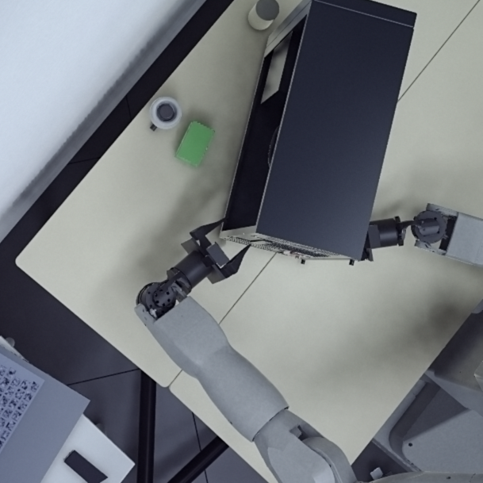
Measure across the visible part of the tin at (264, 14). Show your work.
Actual size ≈ 4.8 cm
Endpoints: (254, 5), (272, 20)
Size in the image = √((272 - 254)² + (20 - 5)²) = 23 px
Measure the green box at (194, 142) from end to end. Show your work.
Actual size ≈ 8.6 cm
Endpoints: (185, 162), (203, 125)
Size in the image = √((203 - 185)² + (162 - 125)²) = 41 px
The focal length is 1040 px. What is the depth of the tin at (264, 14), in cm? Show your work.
Depth = focal length · actual size / size in the image = 1040 · 4.8 / 23 = 217.0 cm
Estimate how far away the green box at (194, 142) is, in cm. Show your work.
Depth = focal length · actual size / size in the image = 1040 · 8.6 / 41 = 218.1 cm
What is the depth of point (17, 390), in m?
2.24
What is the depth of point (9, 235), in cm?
289.0
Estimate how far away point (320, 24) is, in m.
1.78
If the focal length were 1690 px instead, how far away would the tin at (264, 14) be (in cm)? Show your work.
Depth = focal length · actual size / size in the image = 1690 · 4.8 / 23 = 352.7 cm
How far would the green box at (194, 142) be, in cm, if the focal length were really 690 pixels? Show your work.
Depth = focal length · actual size / size in the image = 690 · 8.6 / 41 = 144.7 cm
